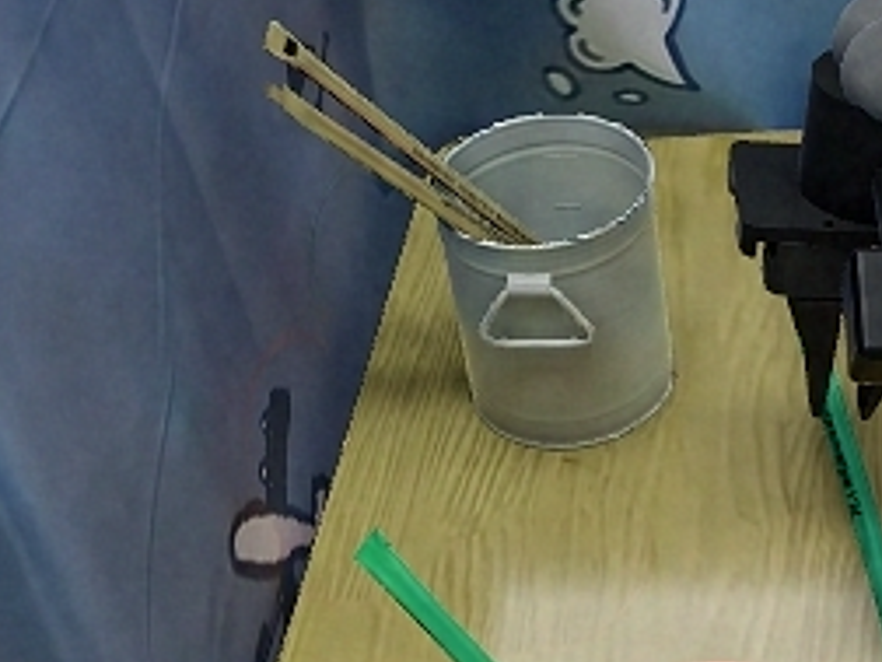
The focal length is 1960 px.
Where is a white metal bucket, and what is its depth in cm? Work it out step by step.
Location: (579, 376)
Edge pixels: (536, 115), (572, 451)
Size in the image = sqrt((572 - 536)**2 + (451 - 115)**2) = 338 px
Physical size ~ 15.0 cm
Distance from the camera = focal length * physical size / size in the image = 1960 * 15.0 / 338 = 87.0 cm
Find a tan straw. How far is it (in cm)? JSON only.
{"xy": [439, 169], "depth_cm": 83.7}
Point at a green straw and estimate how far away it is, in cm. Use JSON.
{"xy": [838, 418], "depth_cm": 86.7}
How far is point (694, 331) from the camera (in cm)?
92.9
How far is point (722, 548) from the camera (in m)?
0.818
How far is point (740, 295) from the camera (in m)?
0.947
